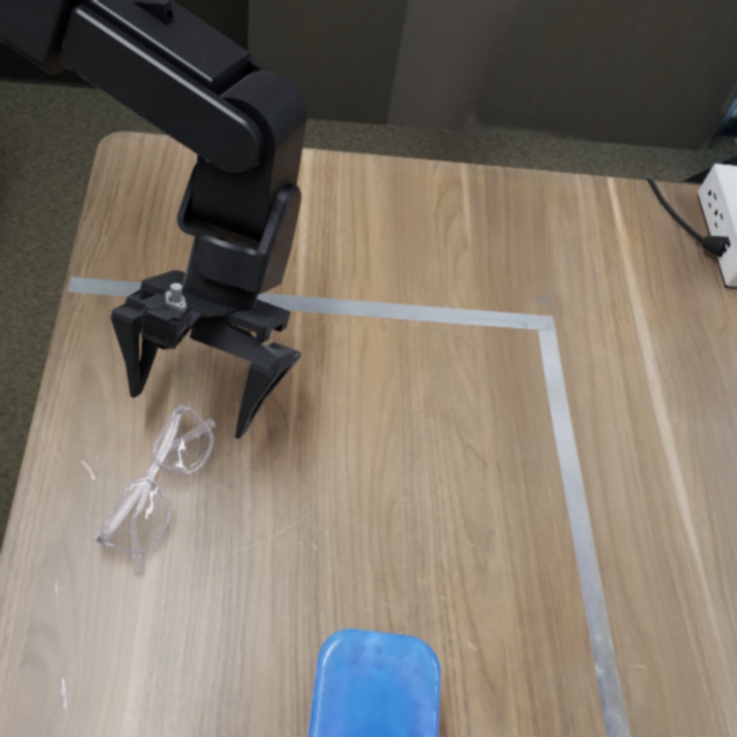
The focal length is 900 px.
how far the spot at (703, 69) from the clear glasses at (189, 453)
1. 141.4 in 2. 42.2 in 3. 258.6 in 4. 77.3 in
4
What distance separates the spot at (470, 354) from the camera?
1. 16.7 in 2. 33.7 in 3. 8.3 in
2
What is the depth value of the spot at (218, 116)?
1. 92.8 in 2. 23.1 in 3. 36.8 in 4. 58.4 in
2
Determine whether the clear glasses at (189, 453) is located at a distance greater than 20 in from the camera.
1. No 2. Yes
2
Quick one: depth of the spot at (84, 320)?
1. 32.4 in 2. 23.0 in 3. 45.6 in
1
